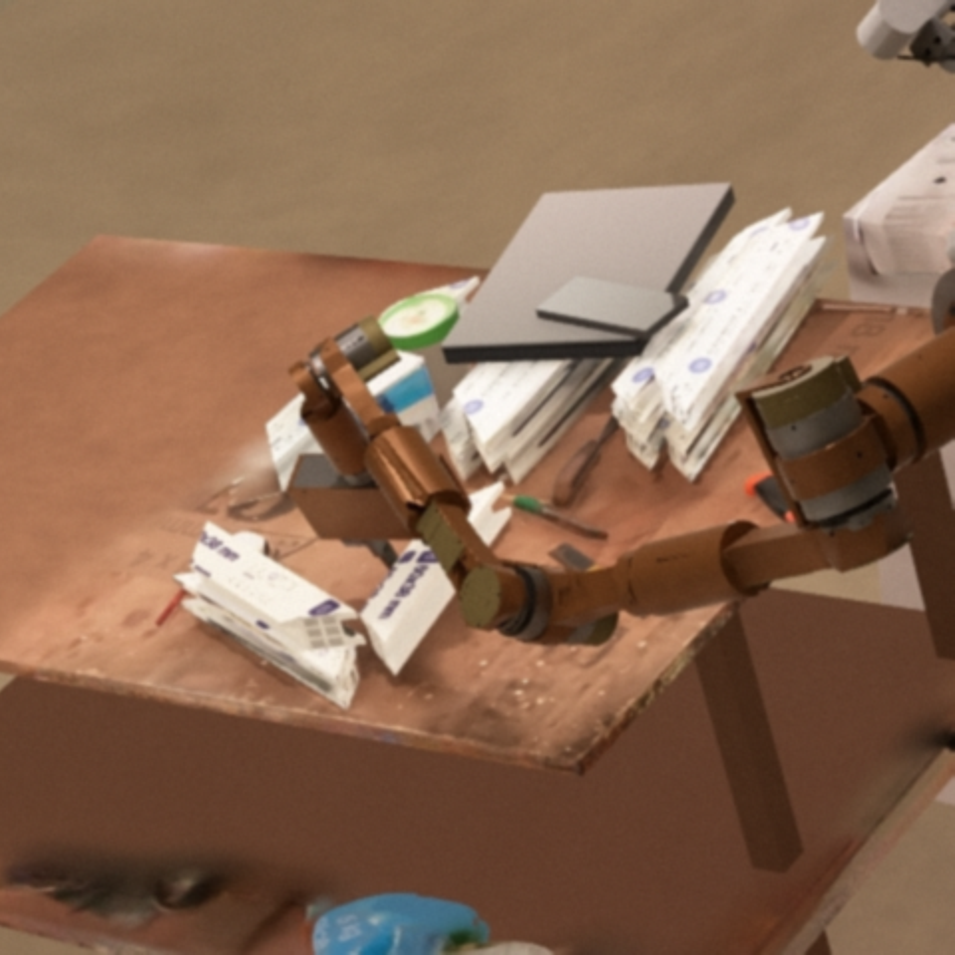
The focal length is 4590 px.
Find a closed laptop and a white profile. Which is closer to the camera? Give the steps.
Closed laptop: at (577, 231), depth ≈ 488.3 cm
White profile: at (396, 639), depth ≈ 441.3 cm
Comparison: 441.3 < 488.3
Answer: white profile
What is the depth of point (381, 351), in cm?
427.4
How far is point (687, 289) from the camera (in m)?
4.897
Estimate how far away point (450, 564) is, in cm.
410.4
